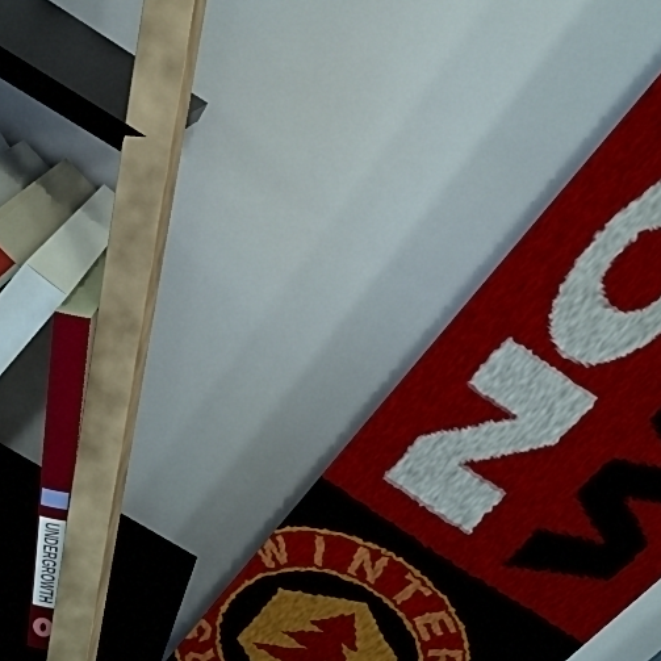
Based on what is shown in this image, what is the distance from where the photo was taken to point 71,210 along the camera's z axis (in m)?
0.419

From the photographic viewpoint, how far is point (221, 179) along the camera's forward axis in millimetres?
459

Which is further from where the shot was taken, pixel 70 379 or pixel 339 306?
pixel 339 306

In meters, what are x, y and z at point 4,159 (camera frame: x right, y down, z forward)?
(-0.179, -0.094, 0.418)

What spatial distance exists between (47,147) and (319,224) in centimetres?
16.9

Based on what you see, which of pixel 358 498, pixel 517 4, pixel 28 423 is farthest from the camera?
pixel 28 423

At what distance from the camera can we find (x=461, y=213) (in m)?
0.460

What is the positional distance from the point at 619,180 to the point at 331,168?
0.157 meters

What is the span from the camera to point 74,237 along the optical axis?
0.386m

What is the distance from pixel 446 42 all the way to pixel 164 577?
15.05 inches

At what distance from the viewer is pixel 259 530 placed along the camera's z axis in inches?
21.82

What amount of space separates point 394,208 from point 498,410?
0.426 ft

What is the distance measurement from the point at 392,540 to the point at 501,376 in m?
0.119

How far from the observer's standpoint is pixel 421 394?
16.74 inches

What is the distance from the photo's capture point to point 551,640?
1.590 feet

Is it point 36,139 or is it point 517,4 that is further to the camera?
point 36,139

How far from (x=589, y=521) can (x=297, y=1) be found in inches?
12.87

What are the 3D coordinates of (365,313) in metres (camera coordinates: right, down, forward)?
(0.022, -0.011, 0.487)

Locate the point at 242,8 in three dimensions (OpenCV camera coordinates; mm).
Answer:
(-48, -176, 421)

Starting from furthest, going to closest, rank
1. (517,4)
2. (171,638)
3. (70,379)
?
(171,638), (517,4), (70,379)

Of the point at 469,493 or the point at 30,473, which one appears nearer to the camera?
the point at 469,493

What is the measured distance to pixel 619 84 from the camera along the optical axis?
42.9cm

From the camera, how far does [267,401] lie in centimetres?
51.4
